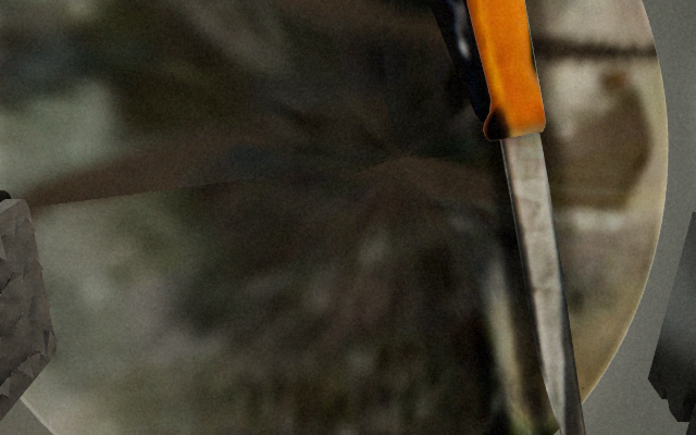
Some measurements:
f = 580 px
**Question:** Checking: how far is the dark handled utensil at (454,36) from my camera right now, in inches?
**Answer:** 6.6 inches from the camera.

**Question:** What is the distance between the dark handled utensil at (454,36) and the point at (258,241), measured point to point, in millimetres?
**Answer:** It comes to 82 millimetres.

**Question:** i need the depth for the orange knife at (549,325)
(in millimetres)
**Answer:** Around 173 millimetres.

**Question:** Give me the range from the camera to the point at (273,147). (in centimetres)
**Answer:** Its depth is about 14.7 centimetres.

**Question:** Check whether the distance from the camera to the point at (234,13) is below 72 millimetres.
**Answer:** no

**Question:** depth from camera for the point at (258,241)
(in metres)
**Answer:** About 0.147 metres from the camera.

